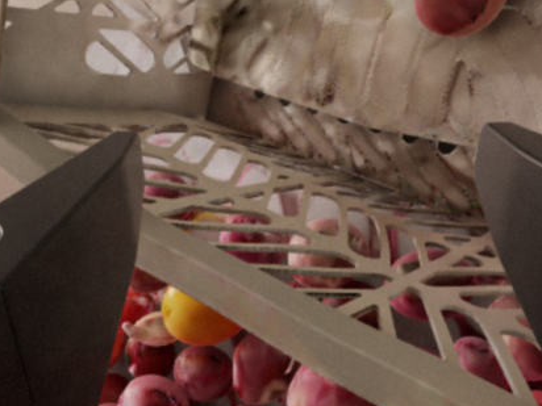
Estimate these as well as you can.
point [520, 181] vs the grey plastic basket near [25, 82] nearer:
Point [520, 181].
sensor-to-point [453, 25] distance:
0.303 m.
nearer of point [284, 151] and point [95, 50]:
Point [284, 151].
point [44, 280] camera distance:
0.067 m.
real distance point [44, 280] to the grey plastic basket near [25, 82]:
0.271 m.
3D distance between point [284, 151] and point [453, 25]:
0.128 m.
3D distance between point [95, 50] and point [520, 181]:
0.451 m.
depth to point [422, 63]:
0.346 m.
